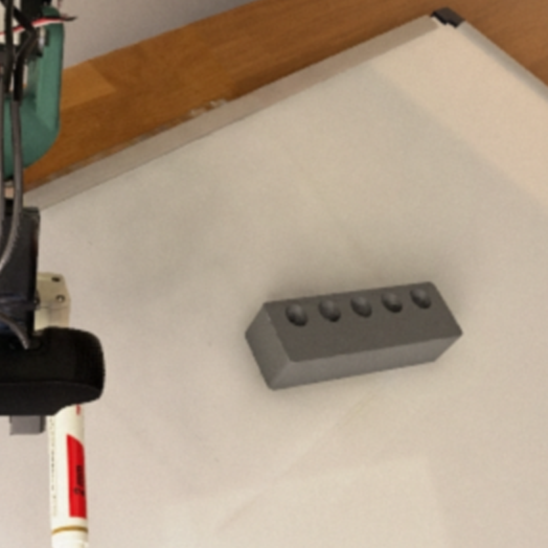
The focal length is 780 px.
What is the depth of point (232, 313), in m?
0.540
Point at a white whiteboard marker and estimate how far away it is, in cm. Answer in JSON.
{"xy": [71, 489], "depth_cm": 34.9}
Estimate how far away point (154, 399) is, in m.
0.485
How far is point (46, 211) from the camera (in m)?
0.542
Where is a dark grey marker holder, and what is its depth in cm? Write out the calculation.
Pixel: (355, 336)
Opposite edges: (346, 291), (361, 375)
Span in the image = sqrt((361 - 346)^2 + (375 - 291)^2) = 85 px
Real span ≈ 5.8 cm
Depth = focal length * real span / span in the image = 780 * 5.8 / 85 = 53.2 cm
